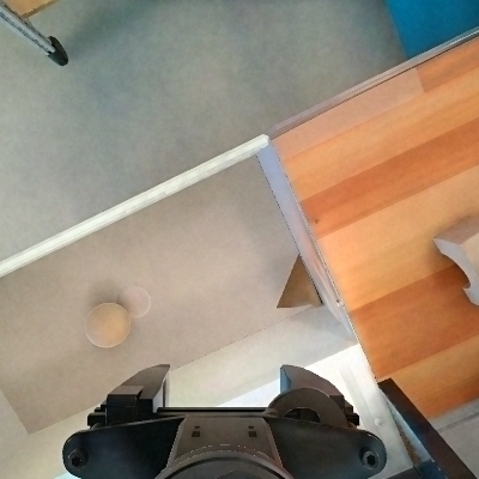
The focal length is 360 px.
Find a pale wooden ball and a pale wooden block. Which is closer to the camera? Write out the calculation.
Pale wooden ball: pixel (108, 322), depth: about 32.0 cm
Pale wooden block: pixel (474, 237), depth: about 22.8 cm
Depths: 22.8 < 32.0
Answer: pale wooden block
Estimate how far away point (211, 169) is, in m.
0.248
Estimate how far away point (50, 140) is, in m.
0.760
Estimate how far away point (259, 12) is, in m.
0.729
